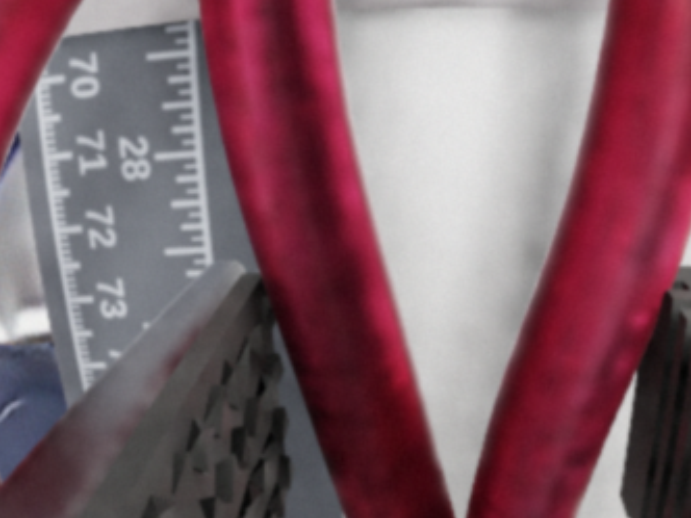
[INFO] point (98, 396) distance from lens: 5 cm
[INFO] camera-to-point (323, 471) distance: 11 cm
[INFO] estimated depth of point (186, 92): 9 cm
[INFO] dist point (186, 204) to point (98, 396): 6 cm
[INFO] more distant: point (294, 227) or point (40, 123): point (40, 123)
